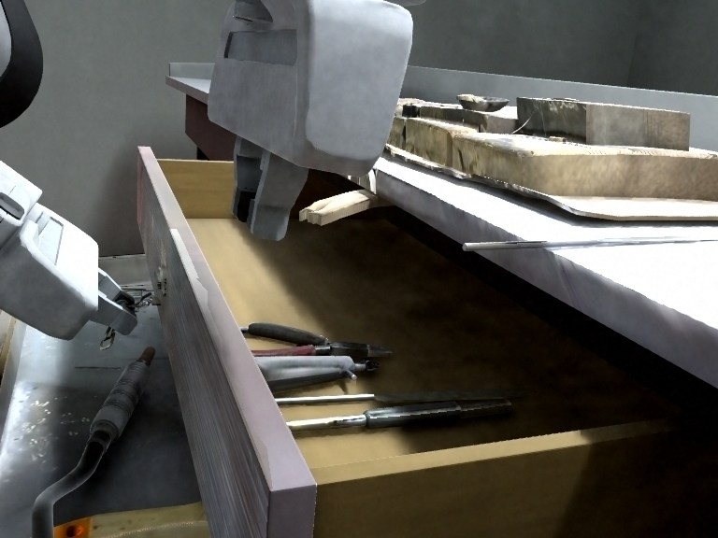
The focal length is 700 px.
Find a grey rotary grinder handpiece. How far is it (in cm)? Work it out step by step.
Position in the image: (116, 402)
Endpoints: (110, 392), (135, 405)
Span in the image = √((135 - 110)² + (405 - 392)²) = 28 px
Actual span ≈ 2.5 cm
Distance = focal length · actual span / span in the image = 700 · 2.5 / 28 = 62.5 cm
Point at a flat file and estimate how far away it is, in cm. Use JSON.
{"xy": [425, 397], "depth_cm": 53.0}
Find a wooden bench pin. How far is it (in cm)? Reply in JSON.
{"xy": [338, 205], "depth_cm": 61.5}
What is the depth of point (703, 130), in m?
0.990
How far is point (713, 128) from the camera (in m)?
0.974
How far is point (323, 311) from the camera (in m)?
0.697
